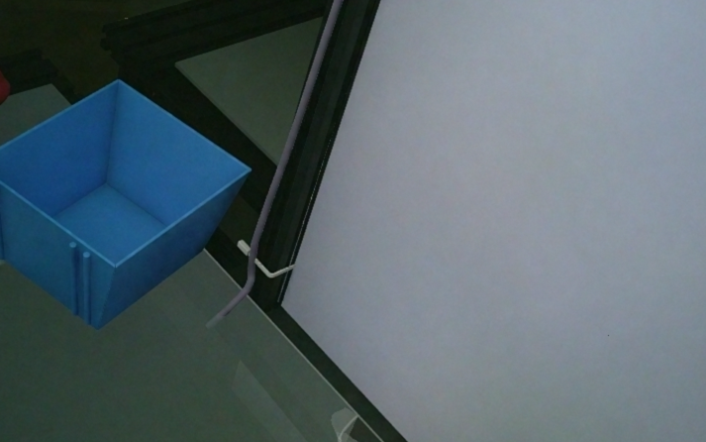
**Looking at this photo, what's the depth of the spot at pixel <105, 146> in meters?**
1.186

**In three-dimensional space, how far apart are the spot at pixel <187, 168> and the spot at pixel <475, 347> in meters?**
0.326

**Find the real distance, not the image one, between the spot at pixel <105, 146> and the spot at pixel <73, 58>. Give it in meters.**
1.226

